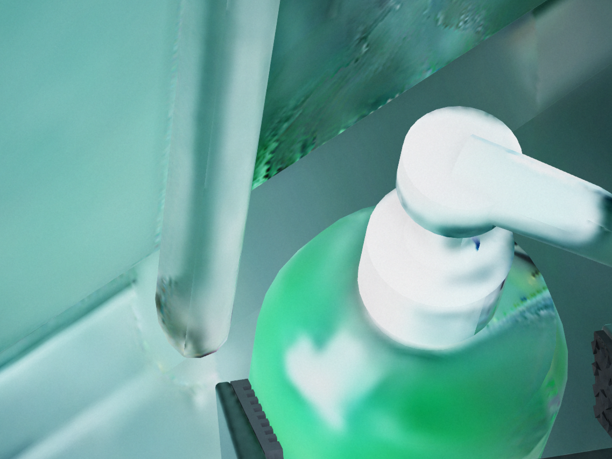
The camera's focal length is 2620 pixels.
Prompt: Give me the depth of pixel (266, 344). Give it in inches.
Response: around 22.7 inches

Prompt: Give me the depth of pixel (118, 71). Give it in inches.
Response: around 23.5 inches

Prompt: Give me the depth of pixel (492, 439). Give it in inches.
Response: around 22.1 inches

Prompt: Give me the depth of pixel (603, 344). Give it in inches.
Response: around 23.2 inches

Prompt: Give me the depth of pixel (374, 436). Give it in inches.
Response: around 21.9 inches

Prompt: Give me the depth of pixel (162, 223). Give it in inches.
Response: around 26.6 inches

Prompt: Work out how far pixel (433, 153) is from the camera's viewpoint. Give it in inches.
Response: around 20.2 inches

